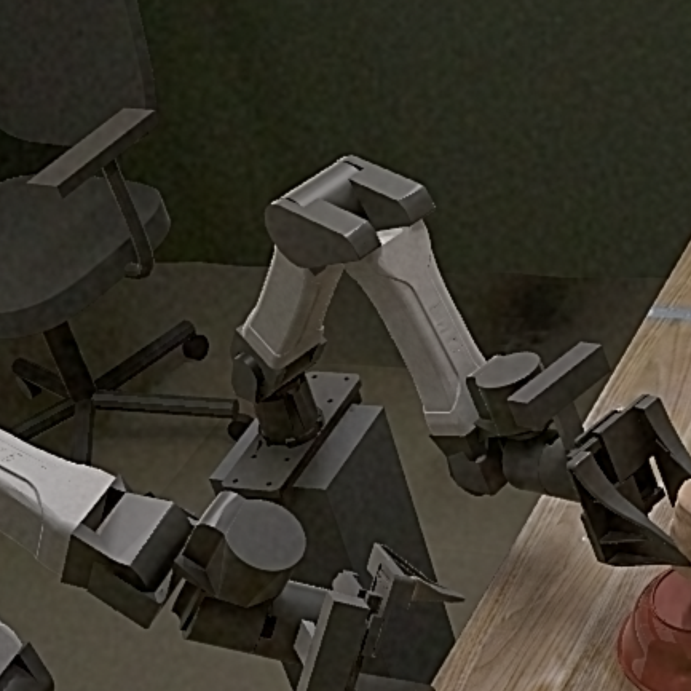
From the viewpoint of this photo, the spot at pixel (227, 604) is 4.0 ft away.
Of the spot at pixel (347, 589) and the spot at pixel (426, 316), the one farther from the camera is the spot at pixel (426, 316).
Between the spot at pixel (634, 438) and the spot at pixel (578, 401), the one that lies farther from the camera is the spot at pixel (578, 401).
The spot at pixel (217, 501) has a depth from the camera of 3.9 ft.
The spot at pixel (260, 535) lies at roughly 3.9 ft from the camera.
